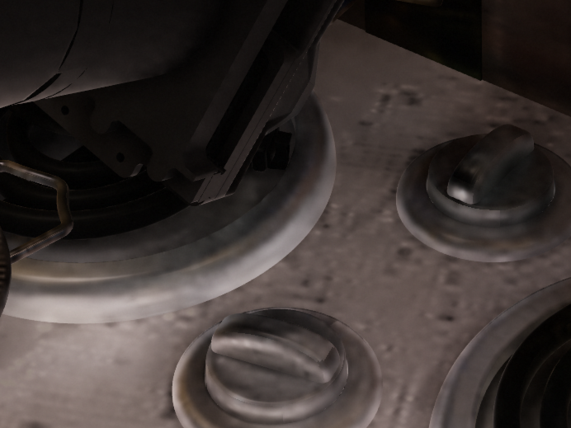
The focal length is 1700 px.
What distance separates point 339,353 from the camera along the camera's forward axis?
438 mm

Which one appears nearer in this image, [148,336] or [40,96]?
[40,96]

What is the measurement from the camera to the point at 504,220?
1.582ft

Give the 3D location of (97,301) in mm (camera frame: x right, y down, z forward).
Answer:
(-51, 24, 465)

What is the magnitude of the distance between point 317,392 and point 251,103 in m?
0.07

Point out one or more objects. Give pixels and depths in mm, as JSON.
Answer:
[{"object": "stove knob", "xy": [265, 378], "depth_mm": 433}]

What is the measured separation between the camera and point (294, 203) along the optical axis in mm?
487

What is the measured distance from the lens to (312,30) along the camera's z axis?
415mm

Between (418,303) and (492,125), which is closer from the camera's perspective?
(418,303)

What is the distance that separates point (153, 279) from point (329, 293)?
0.161 feet

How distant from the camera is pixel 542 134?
524mm

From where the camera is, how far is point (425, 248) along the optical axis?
0.49 meters

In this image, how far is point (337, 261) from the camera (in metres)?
0.48

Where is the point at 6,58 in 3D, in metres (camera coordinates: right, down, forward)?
(-0.055, -0.031, 0.335)

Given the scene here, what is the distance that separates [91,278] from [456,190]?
106mm

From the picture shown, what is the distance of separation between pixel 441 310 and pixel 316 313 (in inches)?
1.37

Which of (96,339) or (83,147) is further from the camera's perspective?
(83,147)

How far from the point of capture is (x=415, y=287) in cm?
47.4
